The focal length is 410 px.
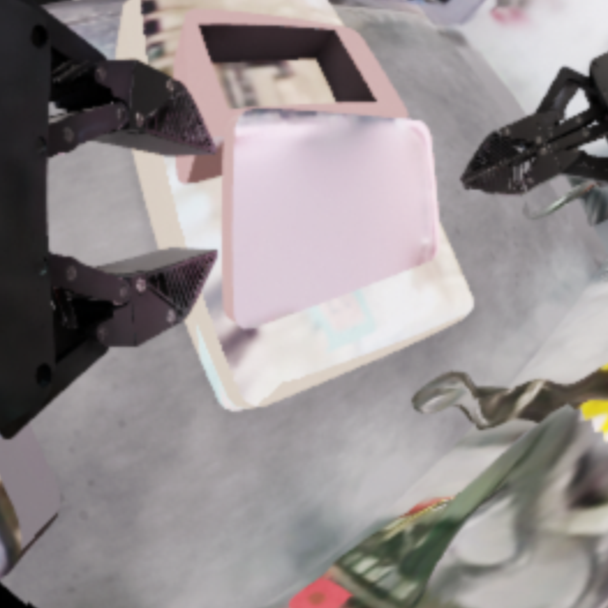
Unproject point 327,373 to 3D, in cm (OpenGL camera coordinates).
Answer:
(1.4, -4.5, -26.5)

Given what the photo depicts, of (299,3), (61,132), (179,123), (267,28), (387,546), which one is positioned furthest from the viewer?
(299,3)

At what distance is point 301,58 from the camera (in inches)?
12.31

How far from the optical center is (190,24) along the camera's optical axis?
0.231 m

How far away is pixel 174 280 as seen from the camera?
15.8 centimetres

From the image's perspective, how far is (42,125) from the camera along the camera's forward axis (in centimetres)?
6.7

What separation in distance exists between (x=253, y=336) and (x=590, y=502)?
0.200 metres

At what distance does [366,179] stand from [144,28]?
228 mm

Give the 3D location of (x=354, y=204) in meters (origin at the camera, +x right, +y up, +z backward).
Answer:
(0.032, 0.062, -0.254)

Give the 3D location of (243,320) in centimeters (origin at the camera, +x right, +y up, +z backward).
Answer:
(-3.4, -0.9, -23.2)

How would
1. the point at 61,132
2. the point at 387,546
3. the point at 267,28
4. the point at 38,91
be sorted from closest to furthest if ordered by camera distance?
the point at 38,91 < the point at 61,132 < the point at 387,546 < the point at 267,28

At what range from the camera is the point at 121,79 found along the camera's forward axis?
10.6 cm

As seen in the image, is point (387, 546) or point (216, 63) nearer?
point (387, 546)

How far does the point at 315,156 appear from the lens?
23.1cm

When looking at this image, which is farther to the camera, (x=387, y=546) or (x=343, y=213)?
(x=343, y=213)

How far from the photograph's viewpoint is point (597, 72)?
0.200m

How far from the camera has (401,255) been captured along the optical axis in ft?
0.935

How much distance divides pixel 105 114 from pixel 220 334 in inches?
6.47

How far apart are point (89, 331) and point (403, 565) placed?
0.620 ft

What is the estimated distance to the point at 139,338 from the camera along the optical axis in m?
0.135

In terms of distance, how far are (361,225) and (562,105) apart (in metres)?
0.180

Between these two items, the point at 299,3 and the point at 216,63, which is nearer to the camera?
the point at 216,63

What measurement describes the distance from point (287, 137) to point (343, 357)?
5.47 inches
